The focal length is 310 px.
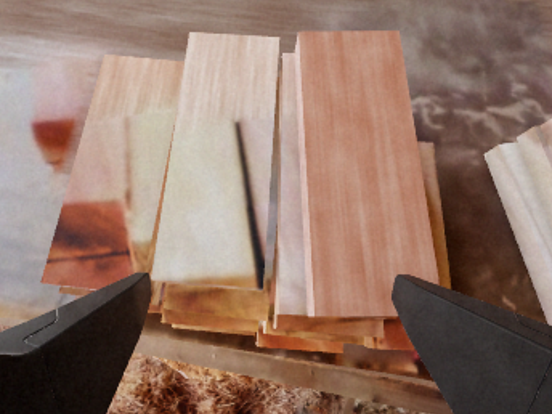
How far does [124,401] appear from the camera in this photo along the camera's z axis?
2.022ft

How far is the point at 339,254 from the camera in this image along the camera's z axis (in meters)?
0.183

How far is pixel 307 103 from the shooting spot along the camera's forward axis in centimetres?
21.7

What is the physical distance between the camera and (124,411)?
24.16 inches

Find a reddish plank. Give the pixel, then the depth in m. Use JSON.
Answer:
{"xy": [350, 215], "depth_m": 0.192}

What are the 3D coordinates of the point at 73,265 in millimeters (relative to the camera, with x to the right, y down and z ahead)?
(-146, 42, 200)

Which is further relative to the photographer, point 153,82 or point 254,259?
point 153,82

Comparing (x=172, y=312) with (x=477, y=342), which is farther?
(x=172, y=312)

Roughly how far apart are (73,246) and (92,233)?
0.016m

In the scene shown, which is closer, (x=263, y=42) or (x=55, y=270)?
(x=55, y=270)

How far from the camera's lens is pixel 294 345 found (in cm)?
25.2

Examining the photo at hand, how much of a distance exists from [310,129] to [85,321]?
177 mm

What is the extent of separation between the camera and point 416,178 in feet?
0.672

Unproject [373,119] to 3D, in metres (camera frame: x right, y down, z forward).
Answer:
(0.061, -0.056, 0.217)

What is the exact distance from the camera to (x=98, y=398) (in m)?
0.068

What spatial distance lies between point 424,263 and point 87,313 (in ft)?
0.580

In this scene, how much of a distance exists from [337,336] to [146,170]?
19.0 centimetres

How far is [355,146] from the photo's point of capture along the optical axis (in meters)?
0.209
